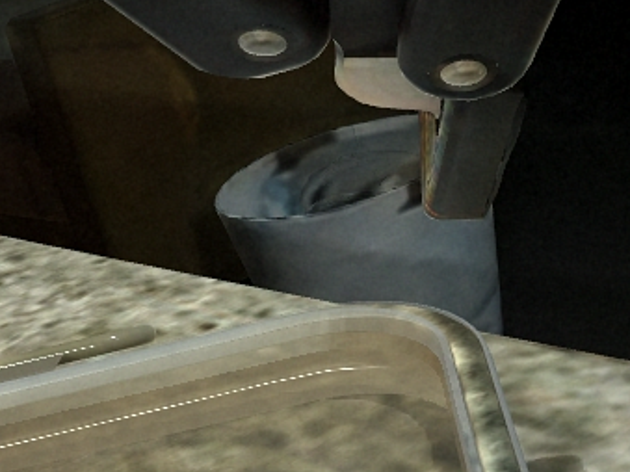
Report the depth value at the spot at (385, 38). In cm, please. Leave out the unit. 13
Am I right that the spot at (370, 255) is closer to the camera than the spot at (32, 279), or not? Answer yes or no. No
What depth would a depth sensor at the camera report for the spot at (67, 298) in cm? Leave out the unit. 32
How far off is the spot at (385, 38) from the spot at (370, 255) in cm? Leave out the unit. 182
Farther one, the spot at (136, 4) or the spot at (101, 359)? spot at (101, 359)
